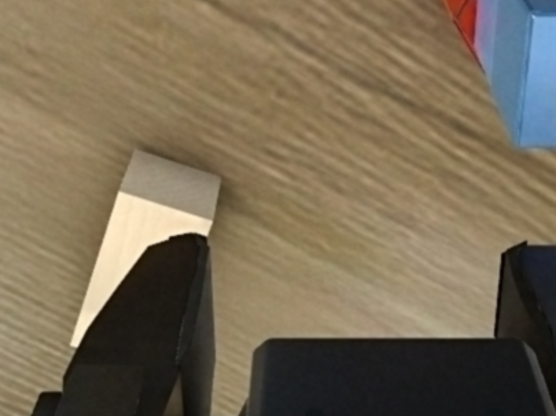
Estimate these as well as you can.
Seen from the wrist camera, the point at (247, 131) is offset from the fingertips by three centimetres left.
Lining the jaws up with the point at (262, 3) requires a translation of two centimetres left and two centimetres up.
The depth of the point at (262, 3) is twenty-eight centimetres.
